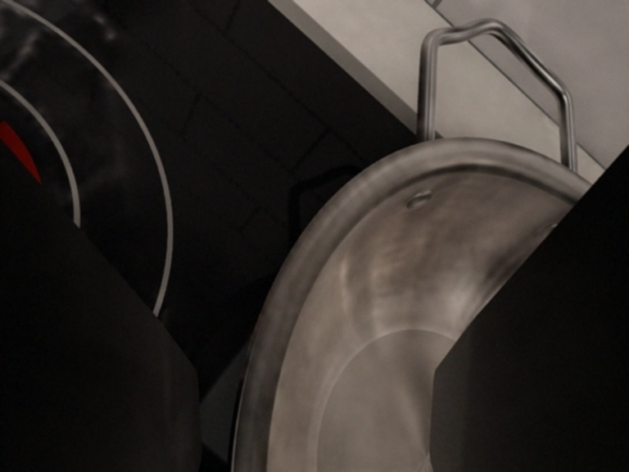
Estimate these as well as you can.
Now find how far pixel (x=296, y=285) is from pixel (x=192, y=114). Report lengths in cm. Approximately 5.5 centimetres
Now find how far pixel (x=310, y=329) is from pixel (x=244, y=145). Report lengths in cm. Approximately 4.0 centimetres
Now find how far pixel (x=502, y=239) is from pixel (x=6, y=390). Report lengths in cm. Approximately 9.9 centimetres
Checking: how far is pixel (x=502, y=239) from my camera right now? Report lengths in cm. Approximately 11.3 centimetres
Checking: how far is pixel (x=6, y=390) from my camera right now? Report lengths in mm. Approximately 28 millimetres
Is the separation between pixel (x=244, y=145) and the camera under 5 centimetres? No
